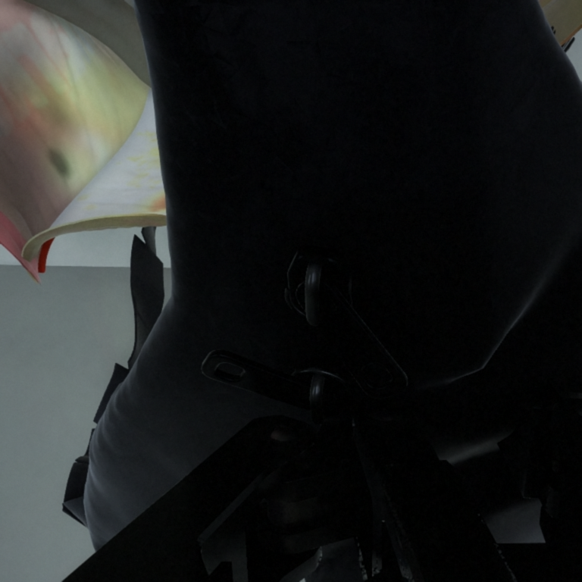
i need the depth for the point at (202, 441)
7.0 in
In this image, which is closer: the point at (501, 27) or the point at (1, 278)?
The point at (501, 27)
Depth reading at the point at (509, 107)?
3.9 in
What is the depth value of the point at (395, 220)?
3.9 in
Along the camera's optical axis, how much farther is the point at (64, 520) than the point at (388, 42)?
17.9 in
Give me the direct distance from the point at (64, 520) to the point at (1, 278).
13.3 in
